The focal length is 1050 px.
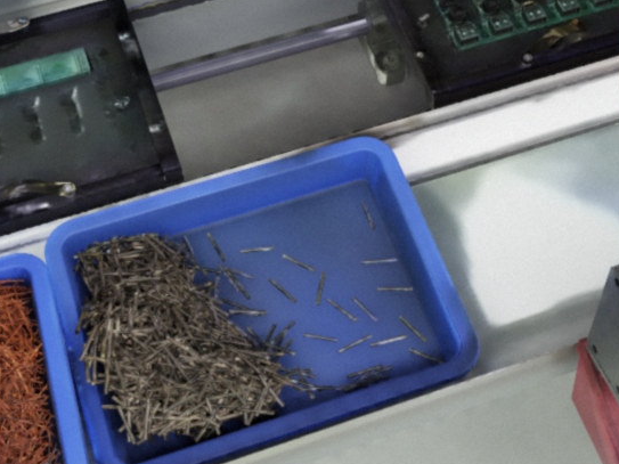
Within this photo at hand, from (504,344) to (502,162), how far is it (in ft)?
0.46

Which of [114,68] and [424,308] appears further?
[114,68]

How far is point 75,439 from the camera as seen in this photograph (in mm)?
587

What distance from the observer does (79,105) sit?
77.0cm

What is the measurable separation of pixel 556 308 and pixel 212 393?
0.765 feet

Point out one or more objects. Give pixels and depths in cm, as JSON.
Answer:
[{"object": "black fixture pallet", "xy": [601, 32], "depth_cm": 80.2}]

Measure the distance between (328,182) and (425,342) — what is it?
13.1 centimetres

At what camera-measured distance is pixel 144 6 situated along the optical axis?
82.5 cm

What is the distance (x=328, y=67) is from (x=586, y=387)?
40.9 centimetres

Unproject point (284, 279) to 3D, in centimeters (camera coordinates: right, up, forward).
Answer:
(-1.6, -3.1, 69.0)

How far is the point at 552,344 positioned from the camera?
67.3 centimetres

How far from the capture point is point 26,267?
0.66 meters

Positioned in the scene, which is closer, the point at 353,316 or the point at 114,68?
the point at 353,316

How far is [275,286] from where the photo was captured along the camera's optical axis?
68.8 centimetres

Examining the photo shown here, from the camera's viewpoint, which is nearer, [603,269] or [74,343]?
[74,343]

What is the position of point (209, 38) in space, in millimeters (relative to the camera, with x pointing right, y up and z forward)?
(-85, 165, 890)

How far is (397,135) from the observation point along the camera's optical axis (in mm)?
755

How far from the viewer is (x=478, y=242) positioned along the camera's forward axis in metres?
0.71
